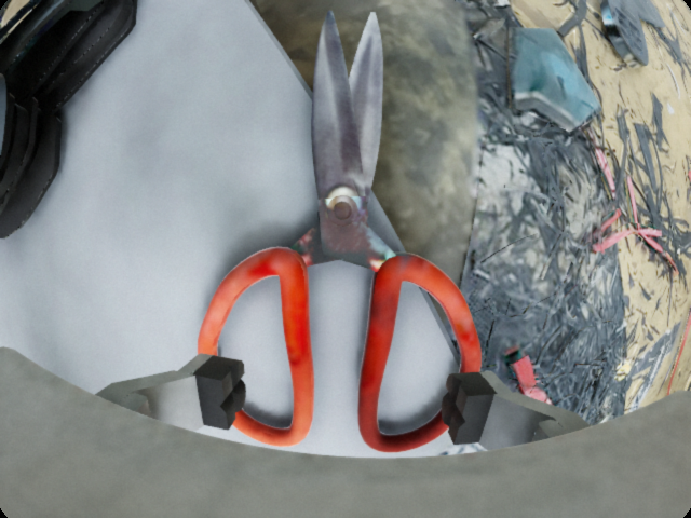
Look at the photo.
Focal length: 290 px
In this image, the depth of point [225, 475] is roughly 0.029 metres.
Along the camera's viewing axis, the red handled shears seen at [351, 165] are 0.118 metres out.
The photo places point [613, 168] at a depth of 0.170 metres.
Depth comparison of point [499, 495] and point [172, 203]: the farther is point [172, 203].
The estimated depth of point [213, 335] from the camera is 0.125 metres.
